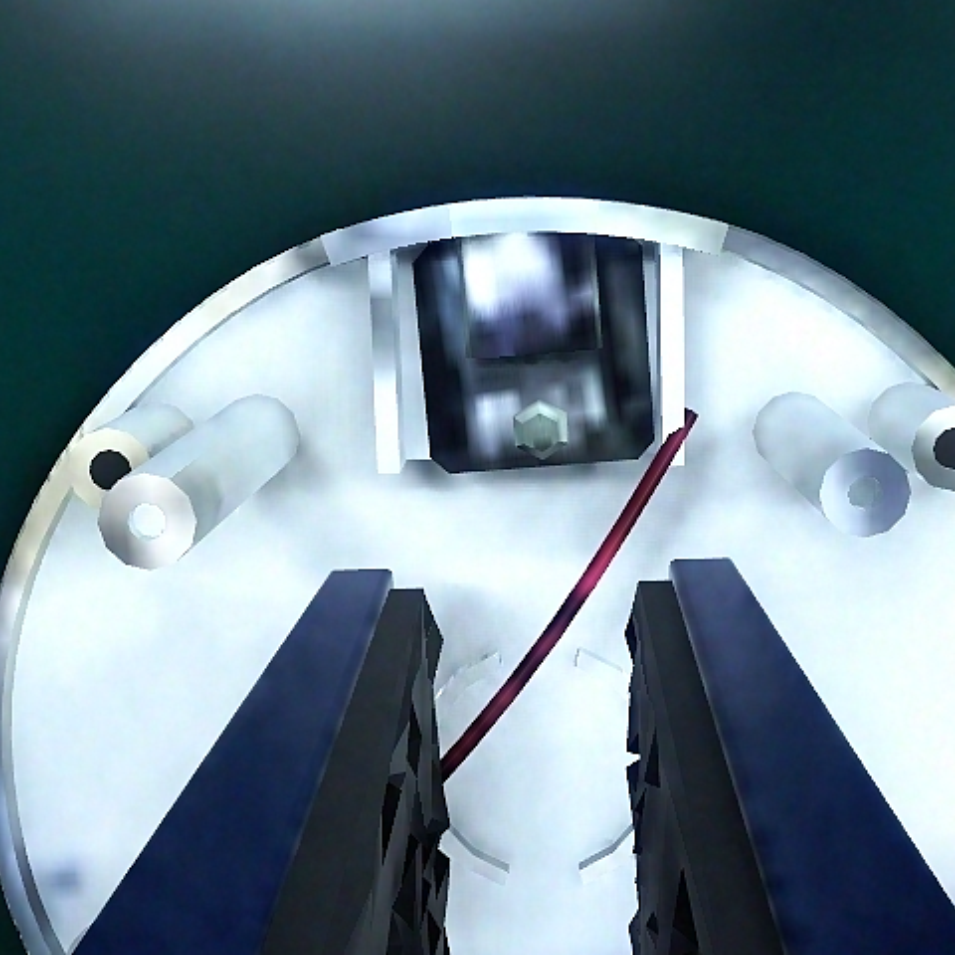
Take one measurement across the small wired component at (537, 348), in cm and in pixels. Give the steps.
Physical size ≈ 1.5 cm
Endpoints: (420, 357), (648, 340)
Apparent size = √((648 − 420)² + (357 − 340)²) = 229 px
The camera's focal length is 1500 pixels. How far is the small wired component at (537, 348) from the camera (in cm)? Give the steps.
Depth = focal length × physical size / apparent size = 1500 × 1.5 / 229 = 9.8 cm
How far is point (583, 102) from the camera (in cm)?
10.8
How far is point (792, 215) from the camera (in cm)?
11.0
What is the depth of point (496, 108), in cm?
10.9
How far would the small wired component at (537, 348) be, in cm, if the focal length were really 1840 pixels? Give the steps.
Depth = focal length × physical size / apparent size = 1840 × 1.5 / 229 = 12.1 cm
